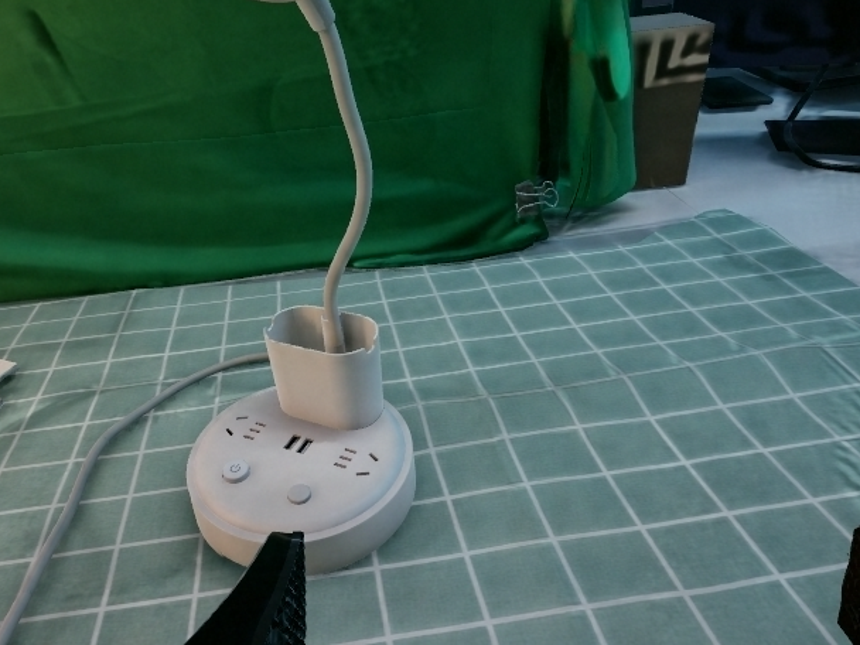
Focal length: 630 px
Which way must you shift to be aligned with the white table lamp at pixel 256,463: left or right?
Left.
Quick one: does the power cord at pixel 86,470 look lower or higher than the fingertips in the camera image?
Higher.
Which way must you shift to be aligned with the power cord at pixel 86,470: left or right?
Left.
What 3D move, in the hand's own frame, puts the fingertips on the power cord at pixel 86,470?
Left: 202 mm, down: 117 mm, forward: 273 mm.
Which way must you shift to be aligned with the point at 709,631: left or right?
Right.
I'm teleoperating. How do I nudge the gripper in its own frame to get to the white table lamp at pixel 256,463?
Left: 88 mm, down: 92 mm, forward: 232 mm.
